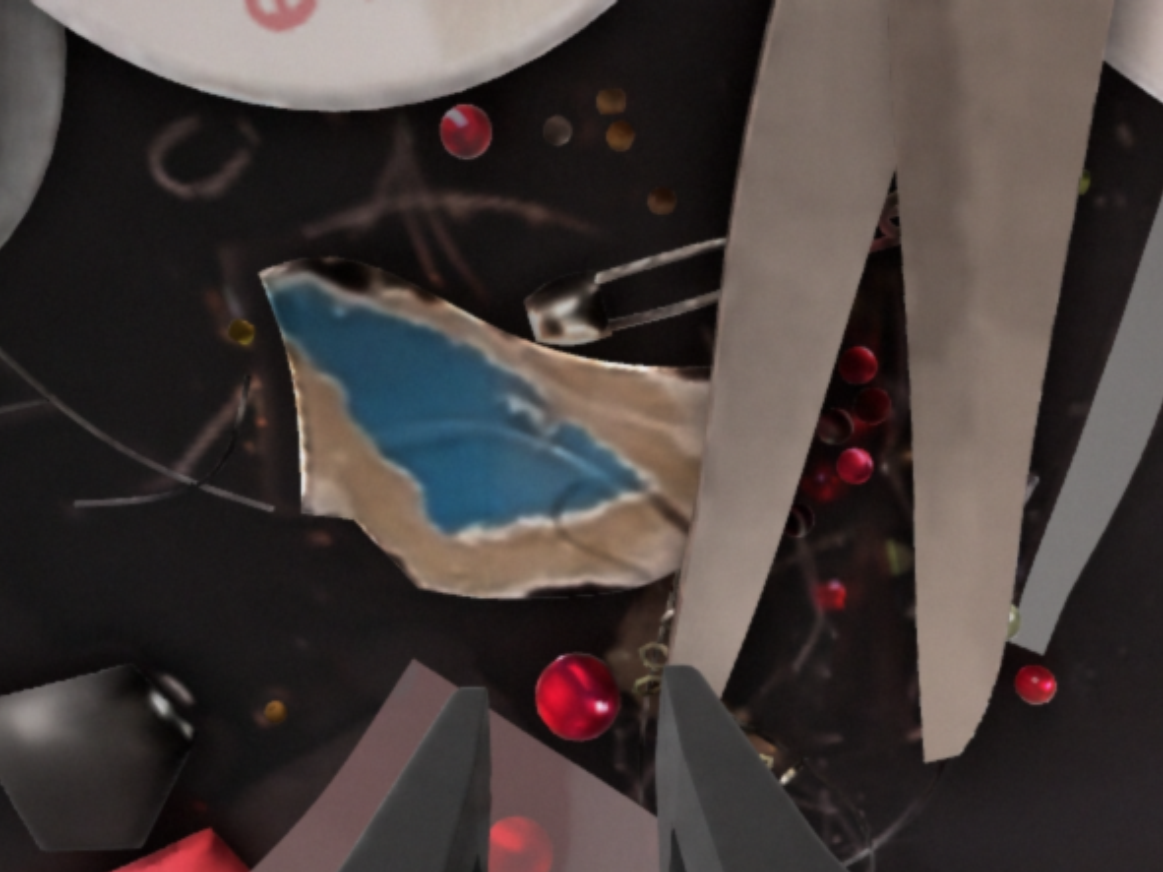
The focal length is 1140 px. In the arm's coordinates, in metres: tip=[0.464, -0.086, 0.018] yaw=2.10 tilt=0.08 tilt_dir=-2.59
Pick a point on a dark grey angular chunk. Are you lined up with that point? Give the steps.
Dark grey angular chunk: pixel (132, 747)
Where the gripper would land: (573, 630)
Offset right in the image ≈ -0.048 m
Offset up in the image ≈ -0.011 m
Image right, in the arm's axes = (cos(yaw), sin(yaw)) = (cos(2.10), sin(2.10)) = (-0.505, 0.863)
Image up, in the arm's axes = (-sin(yaw), cos(yaw)) = (-0.863, -0.505)
Move = offset right · image right + offset up · image up = -0.048 · (-0.505, 0.863) + (-0.011) · (-0.863, -0.505) = (0.034, -0.036) m
New position = tip + move = (0.464, -0.086) + (0.034, -0.036) = (0.498, -0.122) m
Distance to move = √(0.034² + (-0.036)²) = 0.050 m
Lined up (within 0.02 m)? 0.050 ≥ 0.02, so no
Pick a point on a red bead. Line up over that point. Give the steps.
Red bead: pixel (585, 711)
Where the gripper would land: (573, 630)
Offset right in the image ≈ 0.002 m
Offset up in the image ≈ -0.003 m
Image right, in the arm's axes = (cos(yaw), sin(yaw)) = (cos(2.10), sin(2.10)) = (-0.505, 0.863)
Image up, in the arm's axes = (-sin(yaw), cos(yaw)) = (-0.863, -0.505)
Move = offset right · image right + offset up · image up = 0.002 · (-0.505, 0.863) + (-0.003) · (-0.863, -0.505) = (0.002, 0.003) m
New position = tip + move = (0.464, -0.086) + (0.002, 0.003) = (0.466, -0.083) m
Distance to move = √(0.002² + 0.003²) = 0.004 m
Lined up to begin with (within 0.02 m)? 0.004 < 0.02, so yes
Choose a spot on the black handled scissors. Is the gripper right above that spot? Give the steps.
Black handled scissors: pixel (973, 219)
Where the gripper would land: (573, 630)
Offset right in the image ≈ 0.032 m
Offset up in the image ≈ 0.049 m
Image right, in the arm's axes = (cos(yaw), sin(yaw)) = (cos(2.10), sin(2.10)) = (-0.505, 0.863)
Image up, in the arm's axes = (-sin(yaw), cos(yaw)) = (-0.863, -0.505)
Move = offset right · image right + offset up · image up = 0.032 · (-0.505, 0.863) + 0.049 · (-0.863, -0.505) = (-0.058, 0.003) m
New position = tip + move = (0.464, -0.086) + (-0.058, 0.003) = (0.406, -0.083) m
Distance to move = √((-0.058)² + 0.003²) = 0.058 m
Lined up (within 0.02 m)? 0.058 ≥ 0.02, so no
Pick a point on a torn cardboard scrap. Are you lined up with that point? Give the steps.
Torn cardboard scrap: pixel (453, 447)
Where the gripper would land: (573, 630)
Offset right in the image ≈ -0.011 m
Offset up in the image ≈ 0.024 m
Image right, in the arm's axes = (cos(yaw), sin(yaw)) = (cos(2.10), sin(2.10)) = (-0.505, 0.863)
Image up, in the arm's axes = (-sin(yaw), cos(yaw)) = (-0.863, -0.505)
Move = offset right · image right + offset up · image up = -0.011 · (-0.505, 0.863) + 0.024 · (-0.863, -0.505) = (-0.015, -0.022) m
New position = tip + move = (0.464, -0.086) + (-0.015, -0.022) = (0.449, -0.108) m
Distance to move = √((-0.015)² + (-0.022)²) = 0.027 m
Lined up (within 0.02 m)? 0.027 ≥ 0.02, so no
